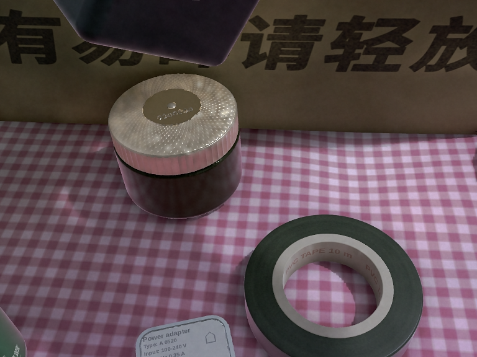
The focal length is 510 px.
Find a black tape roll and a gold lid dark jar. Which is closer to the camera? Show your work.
Black tape roll: pixel (285, 329), depth ≈ 17.3 cm
Gold lid dark jar: pixel (205, 183), depth ≈ 20.9 cm
Depths: 17.3 < 20.9
Closer: black tape roll
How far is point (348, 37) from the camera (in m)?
0.214
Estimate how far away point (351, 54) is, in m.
0.221
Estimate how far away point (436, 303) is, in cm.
19.0
